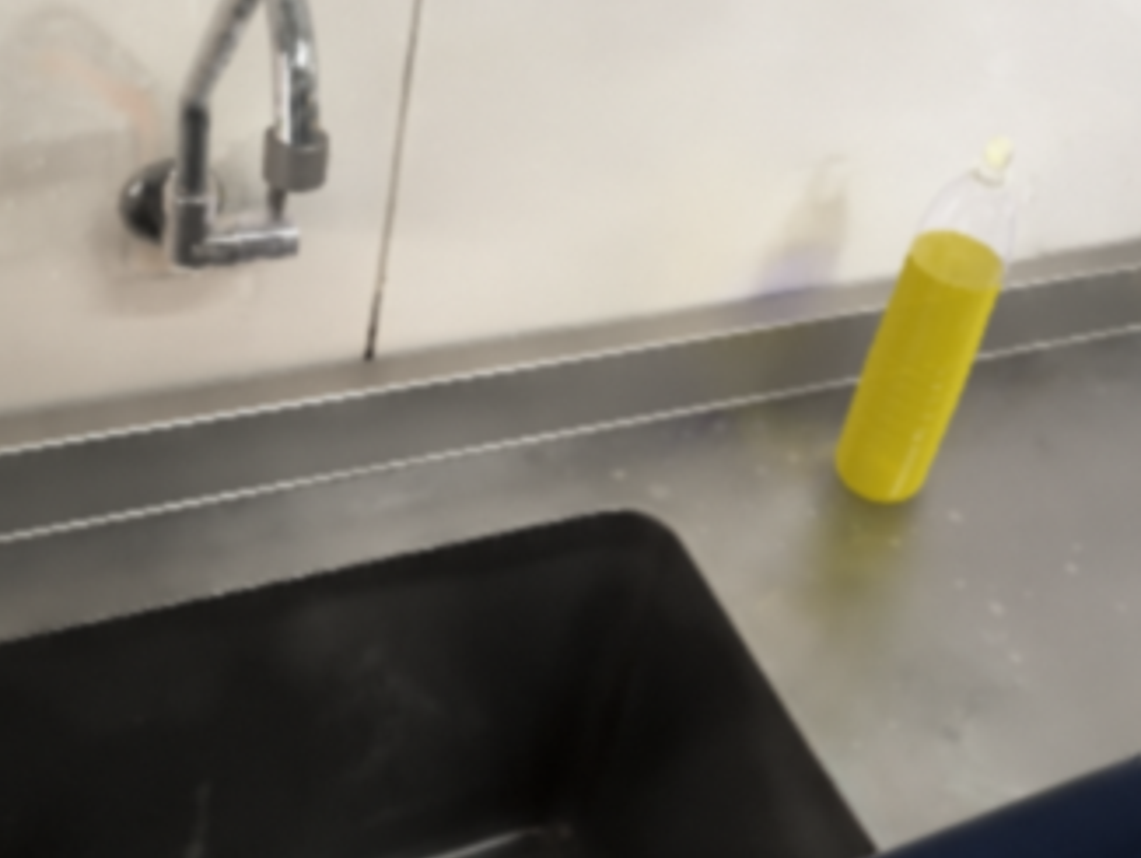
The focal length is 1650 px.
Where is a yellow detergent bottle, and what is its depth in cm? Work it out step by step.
Location: (883, 404)
Edges: (882, 321), (972, 355)
Span in pixels = √((972 − 882)² + (355 − 321)²) = 96 px
True span ≈ 5.4 cm
Distance = focal length × true span / span in pixels = 1650 × 5.4 / 96 = 92.8 cm
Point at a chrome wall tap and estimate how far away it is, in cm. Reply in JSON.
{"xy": [187, 236], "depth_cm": 76.1}
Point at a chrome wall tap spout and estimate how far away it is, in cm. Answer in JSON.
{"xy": [295, 134], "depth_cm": 54.0}
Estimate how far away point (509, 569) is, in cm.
94.2
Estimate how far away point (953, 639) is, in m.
0.926
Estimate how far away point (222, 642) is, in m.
0.868
